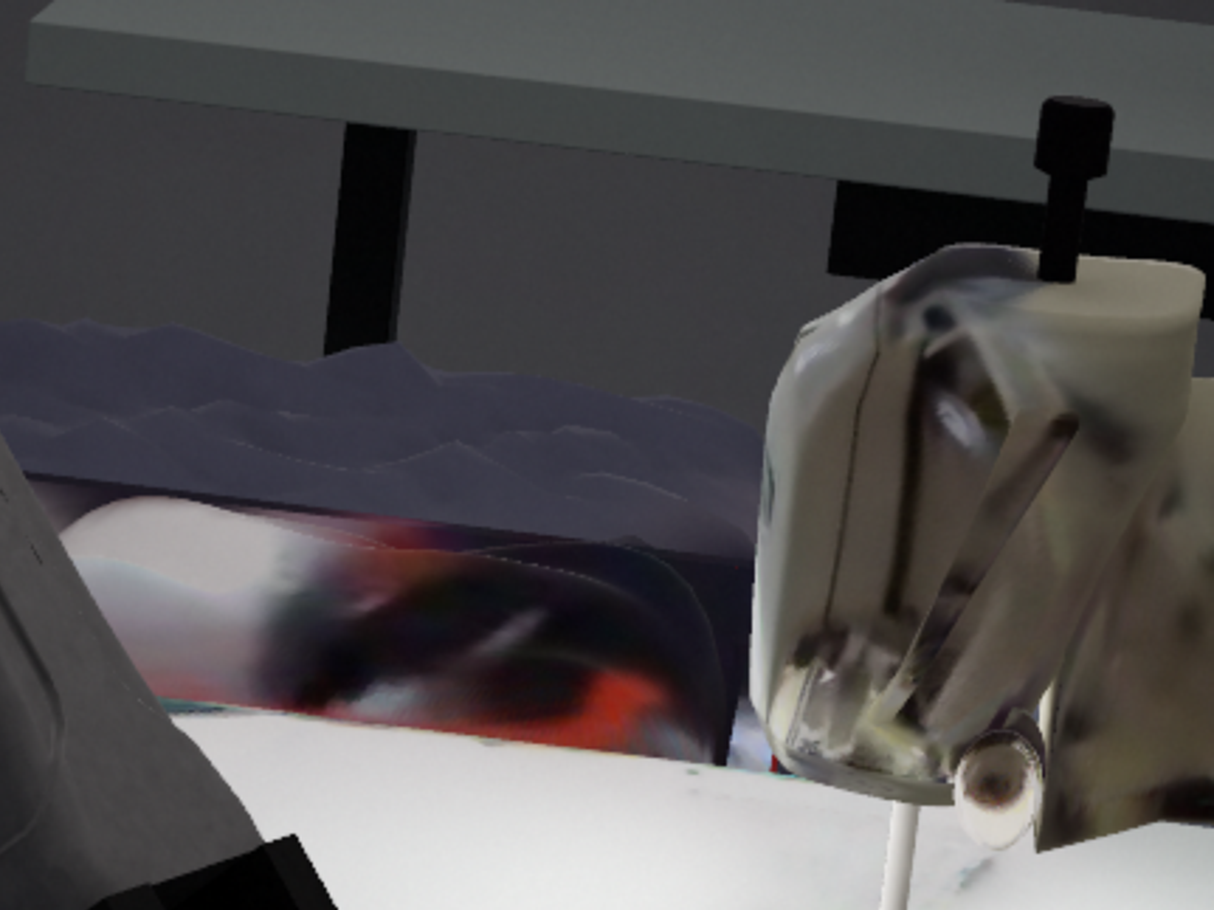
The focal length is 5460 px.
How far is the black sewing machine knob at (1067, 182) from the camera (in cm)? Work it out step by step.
Real size ≈ 4.8 cm
Edges: (1055, 281), (1079, 96)
Size in pixels = √((1079 − 1055)² + (281 − 96)²) = 187 px
Depth = focal length × real size / size in pixels = 5460 × 4.8 / 187 = 140.1 cm
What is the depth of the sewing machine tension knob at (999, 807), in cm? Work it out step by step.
Real size ≈ 3.0 cm
Edges: (999, 730), (999, 850)
Size in pixels = 850 − 730 = 120 px
Depth = focal length × real size / size in pixels = 5460 × 3.0 / 120 = 136.5 cm
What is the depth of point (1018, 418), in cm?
135.5
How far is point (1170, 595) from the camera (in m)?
1.38
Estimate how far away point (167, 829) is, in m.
1.11
